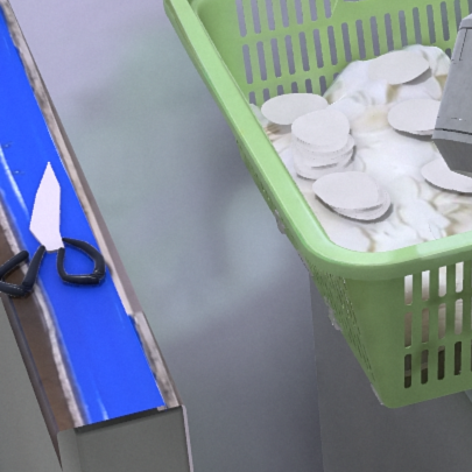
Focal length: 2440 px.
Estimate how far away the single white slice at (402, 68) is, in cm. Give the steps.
Physical span: about 5.9 cm
Opposite edges: (368, 68), (428, 68)
Apparent span = 428 - 368 = 60 px
Depth = focal length * physical span / apparent span = 2440 * 5.9 / 60 = 239.9 cm
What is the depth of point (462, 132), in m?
1.577
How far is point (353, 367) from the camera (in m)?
2.510
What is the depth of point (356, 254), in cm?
191.9
